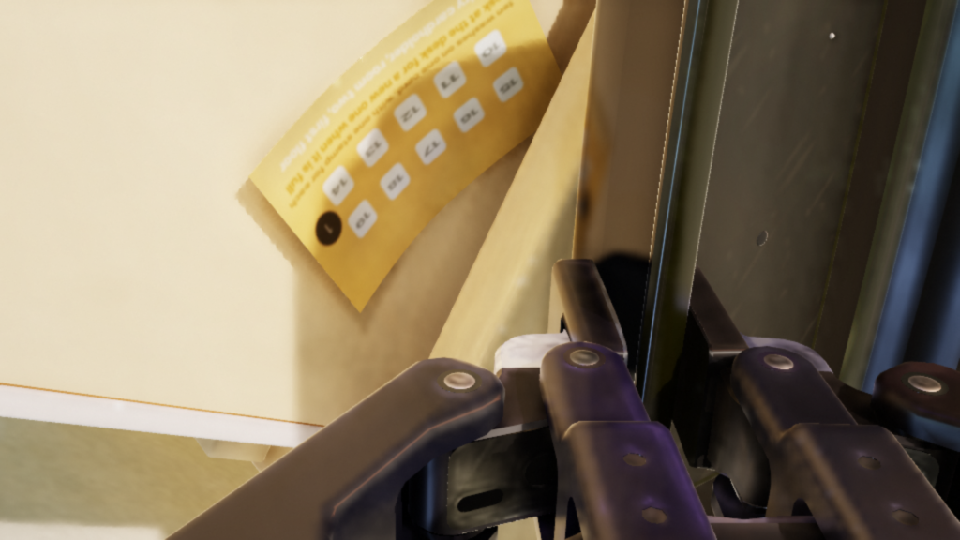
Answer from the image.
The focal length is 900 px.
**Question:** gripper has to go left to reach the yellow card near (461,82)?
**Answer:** Yes.

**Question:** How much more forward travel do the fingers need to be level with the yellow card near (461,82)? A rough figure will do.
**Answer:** Moving straight along its axis, the tool tip reaches the level of the yellow card near (461,82) after 8 centimeters.

